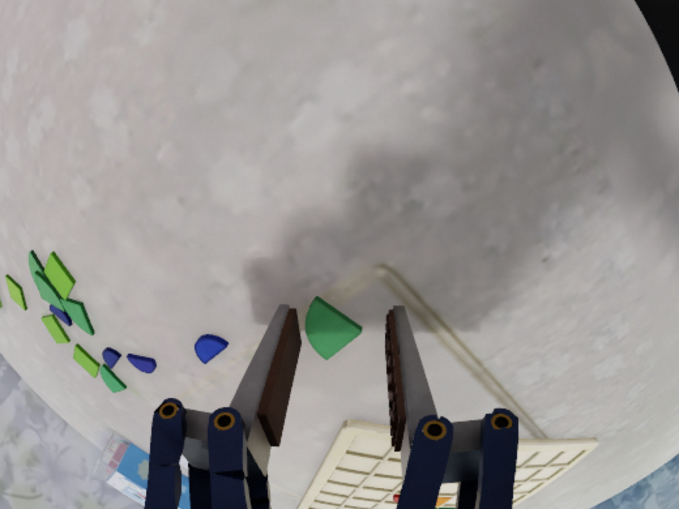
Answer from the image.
| closer one (the spot at (529, 473), the spot at (204, 495)) | spot at (204, 495) |
| measured depth of the spot at (89, 363) (cm) | 19.1 |
| the spot at (358, 329) observed depth (cm) | 13.7 |
